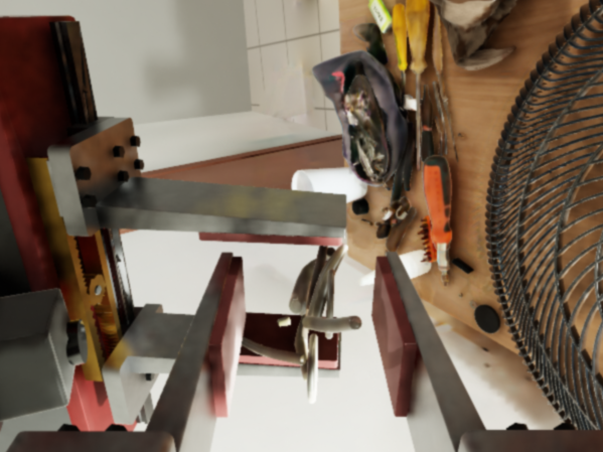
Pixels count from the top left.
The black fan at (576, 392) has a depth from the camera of 41.8 cm.
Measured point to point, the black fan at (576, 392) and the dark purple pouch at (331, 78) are 56.0 cm apart.
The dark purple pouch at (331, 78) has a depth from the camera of 75.7 cm.
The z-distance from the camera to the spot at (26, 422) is 15.9 cm.
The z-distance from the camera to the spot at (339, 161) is 173.5 cm.
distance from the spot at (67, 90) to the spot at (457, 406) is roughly 13.3 cm
